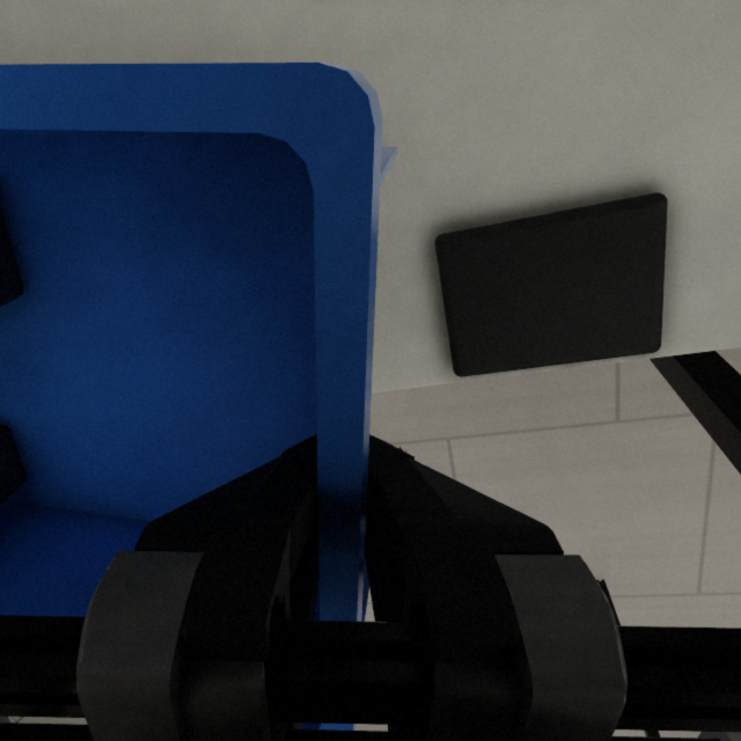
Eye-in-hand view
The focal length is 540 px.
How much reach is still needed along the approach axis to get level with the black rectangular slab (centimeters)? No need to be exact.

9 centimeters

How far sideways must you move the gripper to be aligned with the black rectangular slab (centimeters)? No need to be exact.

10 centimeters right

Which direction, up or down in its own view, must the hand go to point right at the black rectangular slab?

up

